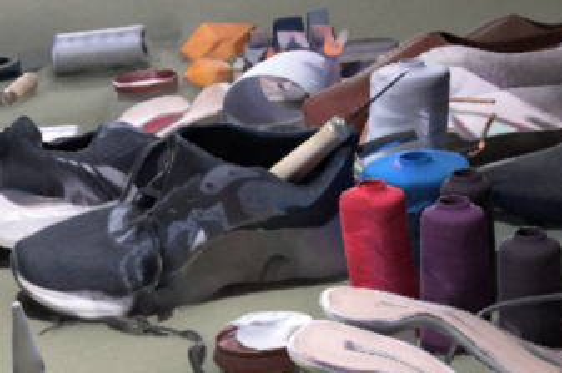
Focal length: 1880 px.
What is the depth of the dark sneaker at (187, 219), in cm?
127.1
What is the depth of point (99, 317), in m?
1.266
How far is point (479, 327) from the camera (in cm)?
111.0
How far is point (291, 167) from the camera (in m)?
1.284
